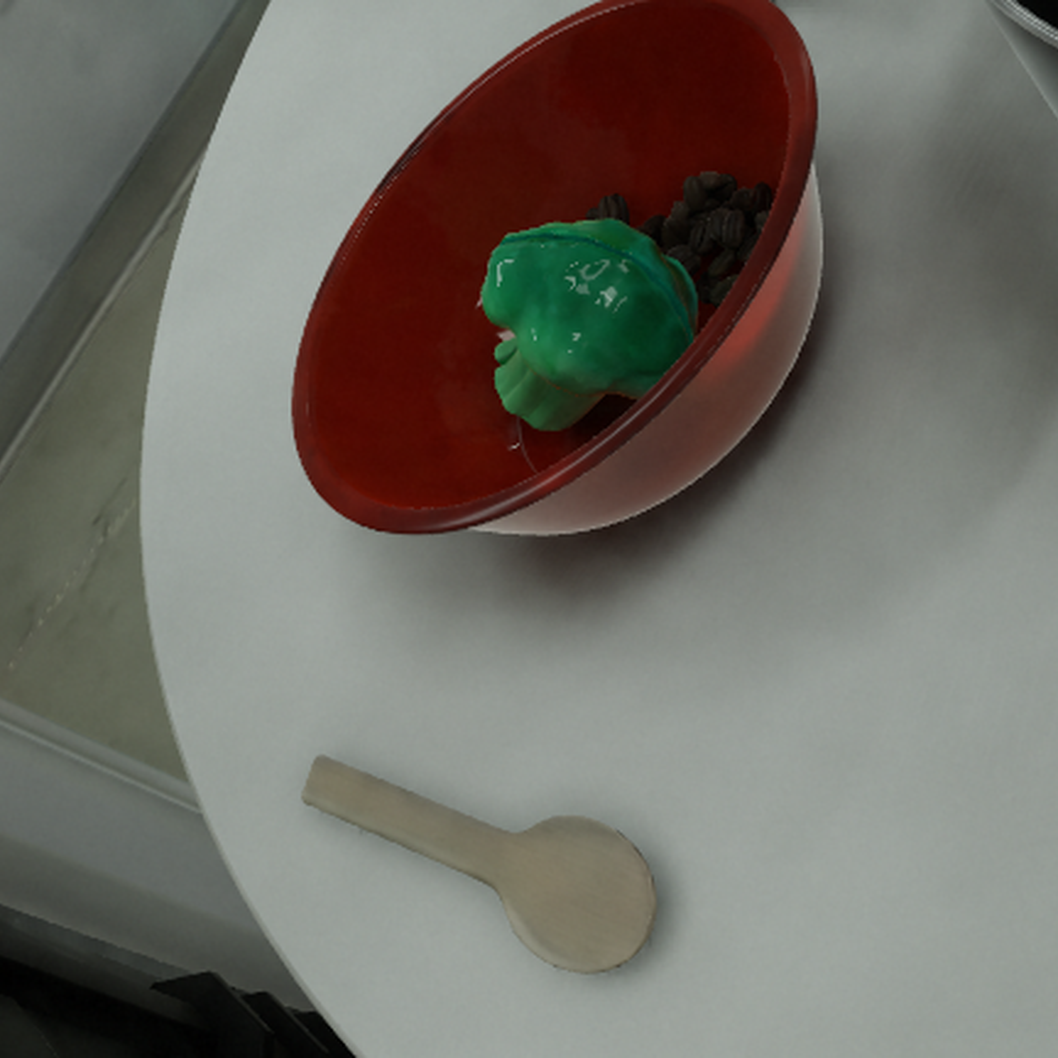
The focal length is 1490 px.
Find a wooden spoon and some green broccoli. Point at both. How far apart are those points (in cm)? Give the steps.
Wooden spoon: at (598, 887), depth ≈ 33.0 cm
Green broccoli: at (598, 322), depth ≈ 36.0 cm
Difference across the image ≈ 12.9 cm
Depth difference = 36.0 − 33.0 = 3.0 cm
Straight-line distance = √(difference across the image² + depth difference²) = √(12.9² + 3.0²) = 13.2 cm
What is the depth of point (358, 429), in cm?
40.5
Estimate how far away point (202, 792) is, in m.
0.444
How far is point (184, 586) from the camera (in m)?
0.506
